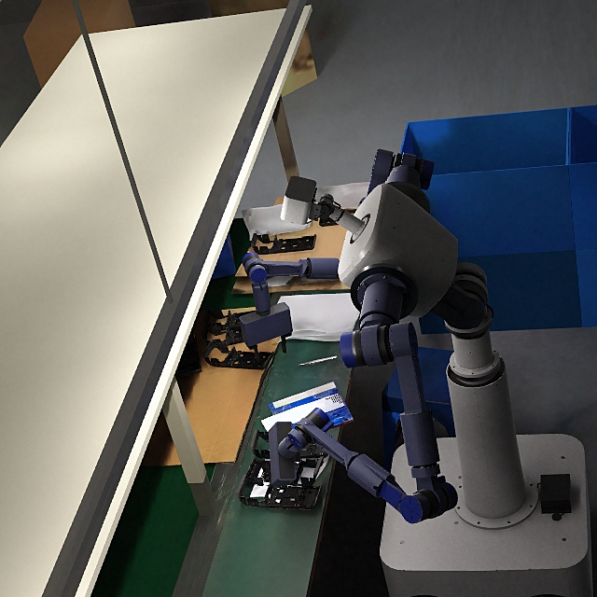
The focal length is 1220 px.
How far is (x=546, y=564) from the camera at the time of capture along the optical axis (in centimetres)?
336.5

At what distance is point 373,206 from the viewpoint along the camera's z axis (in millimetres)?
3116

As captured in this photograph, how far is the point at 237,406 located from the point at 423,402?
0.96 meters

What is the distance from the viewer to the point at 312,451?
3381mm

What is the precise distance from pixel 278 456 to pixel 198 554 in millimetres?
366

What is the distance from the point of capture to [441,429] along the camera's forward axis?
4366 millimetres

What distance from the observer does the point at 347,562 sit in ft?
12.94

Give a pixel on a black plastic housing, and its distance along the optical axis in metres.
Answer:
(310, 502), 3.227 metres

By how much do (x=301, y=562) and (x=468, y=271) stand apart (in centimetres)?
85.8

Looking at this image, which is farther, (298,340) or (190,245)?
(298,340)

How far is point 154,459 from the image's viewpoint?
3534mm

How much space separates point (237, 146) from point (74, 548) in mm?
1361

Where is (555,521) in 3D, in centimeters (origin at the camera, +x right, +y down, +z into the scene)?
(73.2, 63.7, 348.5)

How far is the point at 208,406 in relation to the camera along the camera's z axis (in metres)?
3.67

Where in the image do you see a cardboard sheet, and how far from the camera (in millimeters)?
[305,286], 4079 millimeters

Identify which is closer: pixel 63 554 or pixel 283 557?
pixel 63 554

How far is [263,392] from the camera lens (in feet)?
12.05

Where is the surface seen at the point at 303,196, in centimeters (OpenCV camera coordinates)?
(1.3, -25.5, 304.9)

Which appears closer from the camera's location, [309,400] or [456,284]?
[456,284]
